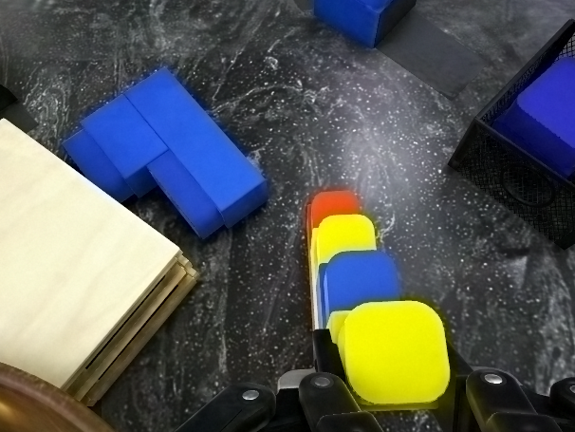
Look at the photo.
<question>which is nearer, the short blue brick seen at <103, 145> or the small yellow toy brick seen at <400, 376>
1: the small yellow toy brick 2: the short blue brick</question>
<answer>1</answer>
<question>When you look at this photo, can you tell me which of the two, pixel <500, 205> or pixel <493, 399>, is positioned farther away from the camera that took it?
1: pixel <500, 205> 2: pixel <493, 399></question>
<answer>1</answer>
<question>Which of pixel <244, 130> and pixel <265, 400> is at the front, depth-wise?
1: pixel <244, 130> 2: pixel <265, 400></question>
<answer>2</answer>
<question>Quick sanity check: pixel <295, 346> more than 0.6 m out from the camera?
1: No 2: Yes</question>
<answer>1</answer>
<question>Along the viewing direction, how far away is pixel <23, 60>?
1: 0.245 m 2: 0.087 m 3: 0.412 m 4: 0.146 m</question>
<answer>3</answer>
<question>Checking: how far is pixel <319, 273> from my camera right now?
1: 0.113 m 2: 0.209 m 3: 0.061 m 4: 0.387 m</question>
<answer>2</answer>
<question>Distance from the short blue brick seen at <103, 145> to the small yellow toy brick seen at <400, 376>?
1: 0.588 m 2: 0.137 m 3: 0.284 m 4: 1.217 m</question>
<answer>3</answer>
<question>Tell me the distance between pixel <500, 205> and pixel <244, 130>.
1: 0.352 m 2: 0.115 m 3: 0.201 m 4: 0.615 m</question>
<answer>3</answer>
